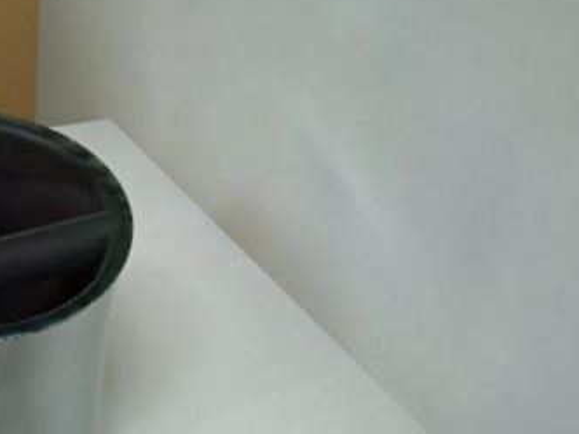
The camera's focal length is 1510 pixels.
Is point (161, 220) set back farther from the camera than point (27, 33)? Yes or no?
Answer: No.
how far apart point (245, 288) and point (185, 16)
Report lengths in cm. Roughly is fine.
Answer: 22 cm.
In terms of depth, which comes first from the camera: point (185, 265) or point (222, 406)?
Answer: Point (222, 406).
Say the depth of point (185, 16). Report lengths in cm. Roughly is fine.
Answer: 113 cm.
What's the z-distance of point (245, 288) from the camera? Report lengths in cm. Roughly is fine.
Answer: 106 cm.
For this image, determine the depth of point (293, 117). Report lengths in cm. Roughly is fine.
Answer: 102 cm.
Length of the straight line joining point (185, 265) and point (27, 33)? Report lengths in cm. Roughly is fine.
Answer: 41 cm.
